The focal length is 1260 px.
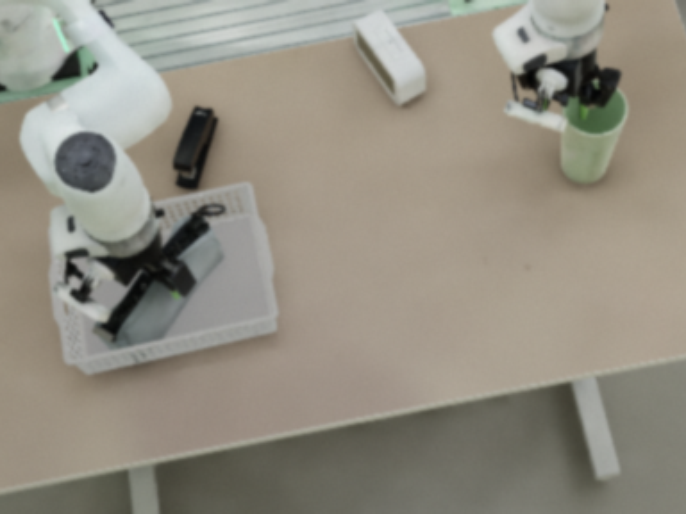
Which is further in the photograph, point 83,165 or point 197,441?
point 197,441

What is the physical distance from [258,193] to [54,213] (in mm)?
367

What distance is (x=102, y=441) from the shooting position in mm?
1696

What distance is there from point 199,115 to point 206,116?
11mm

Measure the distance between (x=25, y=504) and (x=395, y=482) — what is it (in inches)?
29.86

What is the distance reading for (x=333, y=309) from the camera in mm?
1748

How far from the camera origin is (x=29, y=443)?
170.4cm

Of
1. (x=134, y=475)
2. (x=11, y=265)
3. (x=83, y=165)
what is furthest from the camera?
(x=134, y=475)

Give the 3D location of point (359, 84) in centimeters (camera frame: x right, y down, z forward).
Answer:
(2.6, -26.0, 189.7)

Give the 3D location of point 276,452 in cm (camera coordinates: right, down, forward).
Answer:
(-13.8, 40.3, 259.0)

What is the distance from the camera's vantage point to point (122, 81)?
146.8 centimetres

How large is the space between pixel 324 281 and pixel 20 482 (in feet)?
1.608

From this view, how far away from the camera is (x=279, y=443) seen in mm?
2597

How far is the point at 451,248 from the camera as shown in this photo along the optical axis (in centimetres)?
177.2

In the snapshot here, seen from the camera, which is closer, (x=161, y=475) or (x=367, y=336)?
(x=367, y=336)

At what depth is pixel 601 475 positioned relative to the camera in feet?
8.022

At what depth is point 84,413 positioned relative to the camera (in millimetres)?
1715
